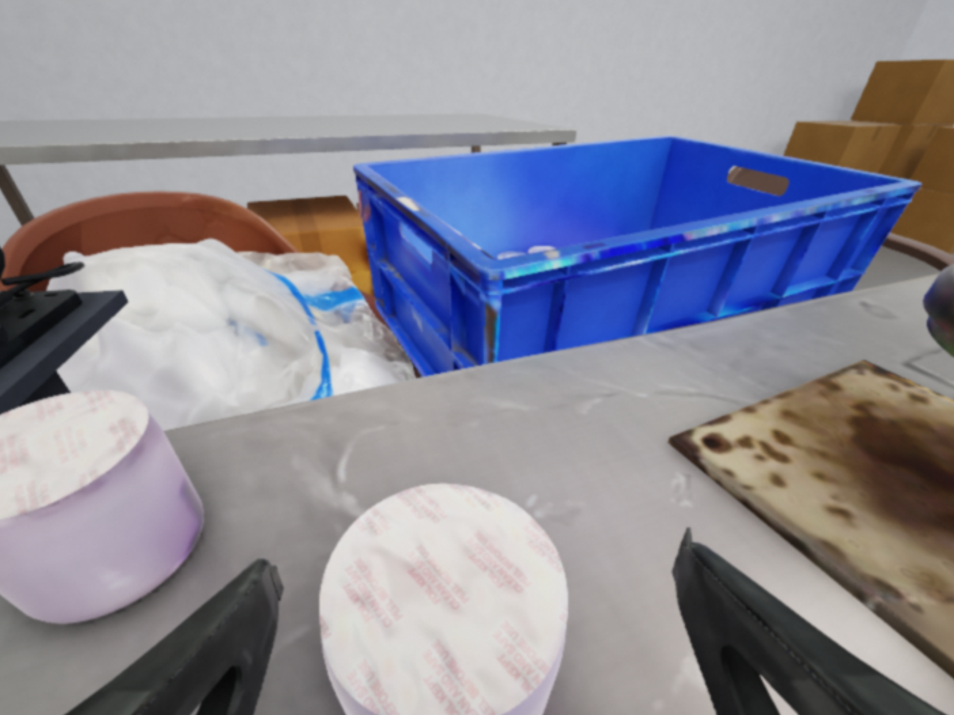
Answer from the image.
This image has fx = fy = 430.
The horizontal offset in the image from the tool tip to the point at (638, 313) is 7 inches to the right.
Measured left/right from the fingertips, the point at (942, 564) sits 7 inches to the right.
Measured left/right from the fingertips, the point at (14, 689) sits 6 inches to the left.
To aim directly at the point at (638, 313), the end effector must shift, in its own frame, down.
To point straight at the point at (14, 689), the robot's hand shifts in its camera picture down.
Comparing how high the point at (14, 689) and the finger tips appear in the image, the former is lower.
